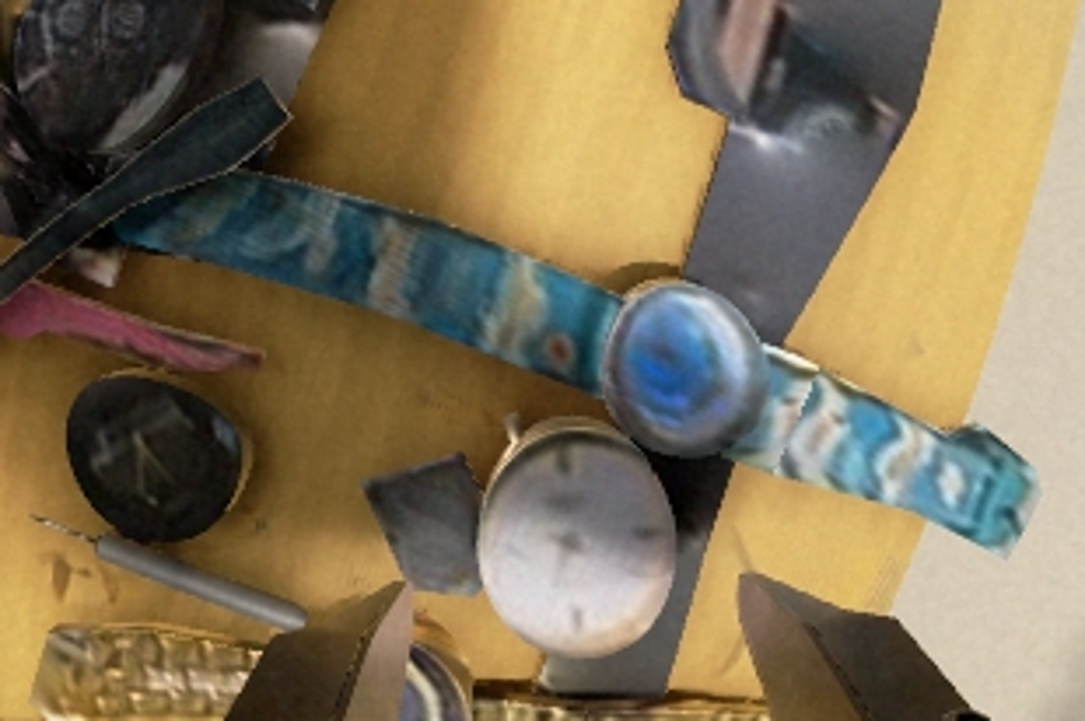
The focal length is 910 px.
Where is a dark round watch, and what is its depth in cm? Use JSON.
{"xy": [162, 488], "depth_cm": 15.7}
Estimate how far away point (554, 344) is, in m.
0.14
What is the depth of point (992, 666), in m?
0.44
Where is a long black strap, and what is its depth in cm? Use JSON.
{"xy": [806, 169], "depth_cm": 14.2}
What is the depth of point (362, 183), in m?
0.15
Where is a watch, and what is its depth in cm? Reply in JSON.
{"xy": [600, 551], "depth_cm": 15.1}
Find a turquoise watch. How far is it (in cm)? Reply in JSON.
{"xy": [285, 232], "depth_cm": 14.4}
